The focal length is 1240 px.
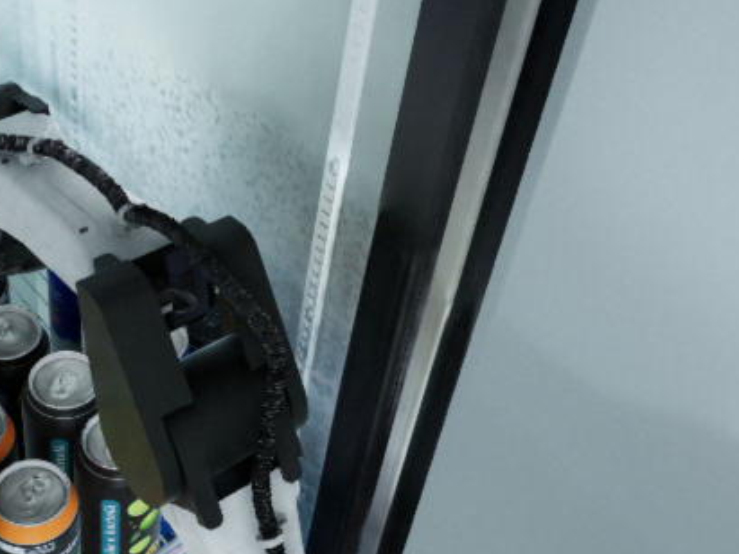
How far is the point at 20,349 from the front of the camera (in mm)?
940

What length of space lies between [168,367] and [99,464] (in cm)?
30.2

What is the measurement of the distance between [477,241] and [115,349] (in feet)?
0.936

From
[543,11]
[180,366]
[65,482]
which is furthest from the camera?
[65,482]

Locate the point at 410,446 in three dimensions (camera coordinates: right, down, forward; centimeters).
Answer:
(3.2, 13.1, 96.3)

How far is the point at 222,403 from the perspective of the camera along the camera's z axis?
0.625 metres

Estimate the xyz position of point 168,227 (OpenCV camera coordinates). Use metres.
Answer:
(-0.099, -0.024, 0.608)

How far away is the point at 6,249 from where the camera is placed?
0.910 meters

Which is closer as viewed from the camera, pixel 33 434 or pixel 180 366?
pixel 180 366

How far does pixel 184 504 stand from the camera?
0.631m

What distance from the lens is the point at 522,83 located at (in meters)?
0.704

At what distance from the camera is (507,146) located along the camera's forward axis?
73.4cm

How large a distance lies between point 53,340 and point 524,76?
56.3 centimetres

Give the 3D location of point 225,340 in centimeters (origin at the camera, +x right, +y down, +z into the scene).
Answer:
(-7.6, 3.4, 65.5)

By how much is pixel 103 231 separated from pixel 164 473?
0.128 meters

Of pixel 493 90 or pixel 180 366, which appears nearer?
pixel 180 366

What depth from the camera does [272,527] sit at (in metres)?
0.639

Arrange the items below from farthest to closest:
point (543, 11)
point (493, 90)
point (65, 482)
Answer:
point (65, 482) > point (493, 90) > point (543, 11)

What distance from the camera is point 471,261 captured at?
0.806 meters

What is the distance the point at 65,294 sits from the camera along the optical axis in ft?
3.391

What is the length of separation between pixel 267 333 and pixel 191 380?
0.055 metres

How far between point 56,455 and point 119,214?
0.369 m
